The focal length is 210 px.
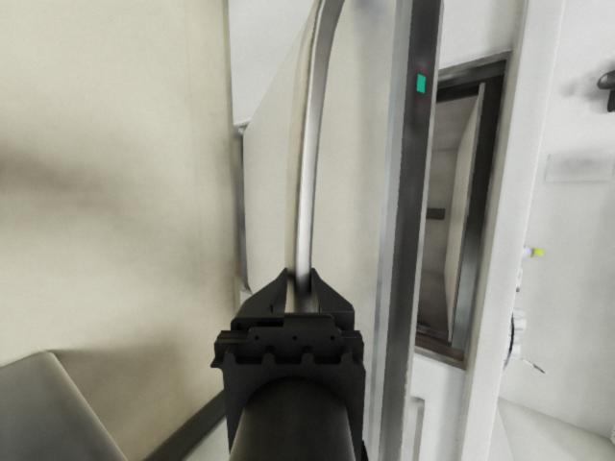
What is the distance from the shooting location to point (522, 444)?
29.06 inches

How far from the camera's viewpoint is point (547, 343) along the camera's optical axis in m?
0.82

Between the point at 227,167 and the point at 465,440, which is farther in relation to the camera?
the point at 227,167

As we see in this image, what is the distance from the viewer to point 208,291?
81.0 cm

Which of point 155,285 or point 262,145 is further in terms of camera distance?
point 155,285

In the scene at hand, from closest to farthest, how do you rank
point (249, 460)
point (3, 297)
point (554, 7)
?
1. point (249, 460)
2. point (554, 7)
3. point (3, 297)

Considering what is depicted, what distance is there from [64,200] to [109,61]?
363mm

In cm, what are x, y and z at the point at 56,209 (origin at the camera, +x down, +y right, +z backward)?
(-4.7, -57.2, -46.9)

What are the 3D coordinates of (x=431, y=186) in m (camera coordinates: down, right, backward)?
(-0.193, 0.549, -0.909)

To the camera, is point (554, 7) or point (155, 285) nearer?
point (554, 7)

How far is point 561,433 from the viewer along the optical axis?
773 millimetres

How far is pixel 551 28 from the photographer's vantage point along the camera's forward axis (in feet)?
1.01

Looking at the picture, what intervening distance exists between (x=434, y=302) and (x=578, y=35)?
3.319 ft

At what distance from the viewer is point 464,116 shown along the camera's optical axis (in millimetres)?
538

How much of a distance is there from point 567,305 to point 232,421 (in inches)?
48.36

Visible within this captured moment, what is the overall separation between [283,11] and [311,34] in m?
0.62

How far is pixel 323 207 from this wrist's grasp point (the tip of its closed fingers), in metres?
0.09

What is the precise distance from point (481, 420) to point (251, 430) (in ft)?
1.91

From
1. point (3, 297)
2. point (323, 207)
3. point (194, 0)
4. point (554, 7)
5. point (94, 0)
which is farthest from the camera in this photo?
point (194, 0)

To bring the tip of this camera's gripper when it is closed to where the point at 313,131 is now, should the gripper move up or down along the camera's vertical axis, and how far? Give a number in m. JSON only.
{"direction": "up", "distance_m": 0.126}

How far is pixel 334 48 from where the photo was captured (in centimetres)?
22.0

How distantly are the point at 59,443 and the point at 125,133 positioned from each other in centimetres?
63.6

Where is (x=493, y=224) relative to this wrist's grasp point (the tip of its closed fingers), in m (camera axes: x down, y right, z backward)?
(-0.054, 0.348, -0.174)

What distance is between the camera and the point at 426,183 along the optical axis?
0.696ft

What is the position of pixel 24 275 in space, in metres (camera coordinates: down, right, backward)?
(0.095, -0.604, -0.440)

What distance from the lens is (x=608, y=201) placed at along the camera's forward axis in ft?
2.28

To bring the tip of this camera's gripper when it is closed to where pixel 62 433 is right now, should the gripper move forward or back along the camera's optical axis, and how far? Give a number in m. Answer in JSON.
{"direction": "forward", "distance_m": 0.082}
